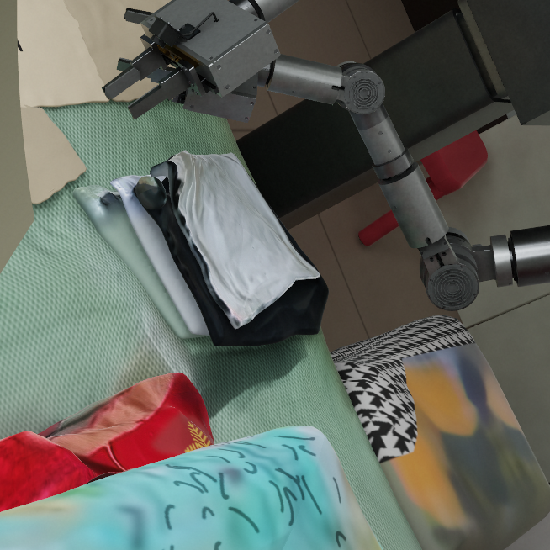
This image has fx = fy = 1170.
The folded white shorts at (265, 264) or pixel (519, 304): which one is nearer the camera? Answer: the folded white shorts at (265, 264)
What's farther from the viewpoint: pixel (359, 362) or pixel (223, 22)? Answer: pixel (359, 362)
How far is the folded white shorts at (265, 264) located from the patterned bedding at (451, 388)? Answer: 0.51m
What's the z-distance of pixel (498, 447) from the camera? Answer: 1.92m
